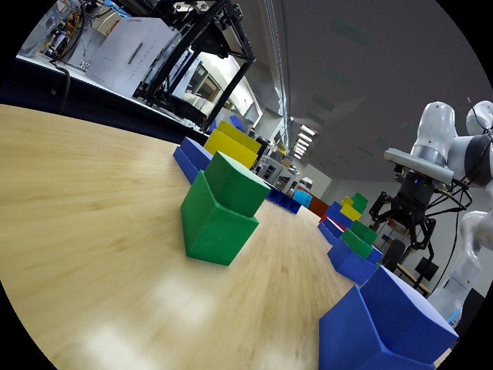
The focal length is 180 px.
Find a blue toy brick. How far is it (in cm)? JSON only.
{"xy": [346, 265], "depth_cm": 21.5}
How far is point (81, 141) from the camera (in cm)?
12.6
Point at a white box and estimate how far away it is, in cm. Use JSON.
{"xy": [128, 37], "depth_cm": 28.3}
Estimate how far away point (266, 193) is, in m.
0.10
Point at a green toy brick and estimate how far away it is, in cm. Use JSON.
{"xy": [222, 229], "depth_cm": 9.9}
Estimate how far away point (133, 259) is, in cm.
7.1
